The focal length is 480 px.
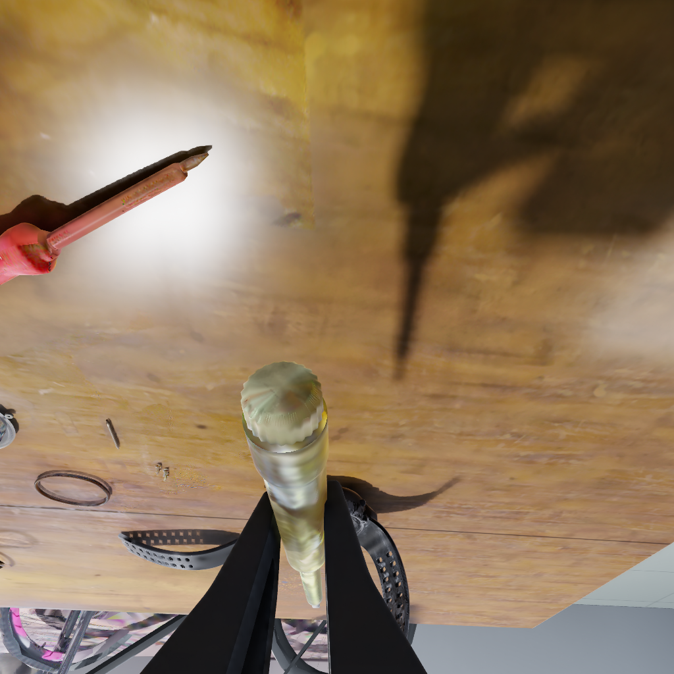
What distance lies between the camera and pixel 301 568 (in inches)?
5.08

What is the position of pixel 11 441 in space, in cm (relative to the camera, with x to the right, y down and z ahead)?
(-16.1, 5.2, 24.0)

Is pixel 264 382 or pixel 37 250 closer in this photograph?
pixel 264 382

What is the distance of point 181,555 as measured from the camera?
0.320m

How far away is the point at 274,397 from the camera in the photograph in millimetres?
76

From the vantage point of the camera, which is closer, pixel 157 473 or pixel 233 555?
pixel 233 555

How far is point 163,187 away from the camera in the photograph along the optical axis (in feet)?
0.451

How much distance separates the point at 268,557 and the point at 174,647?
3.1 centimetres

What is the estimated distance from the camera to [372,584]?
3.31 inches

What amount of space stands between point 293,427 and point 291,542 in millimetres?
53

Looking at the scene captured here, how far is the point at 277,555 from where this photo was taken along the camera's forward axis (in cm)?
11.7

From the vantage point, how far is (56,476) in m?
0.268

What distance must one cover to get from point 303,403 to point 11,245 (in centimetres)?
11.9

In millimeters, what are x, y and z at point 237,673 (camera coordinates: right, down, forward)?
(-16, 54, 78)

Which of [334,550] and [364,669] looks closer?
[364,669]

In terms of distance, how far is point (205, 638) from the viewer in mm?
76
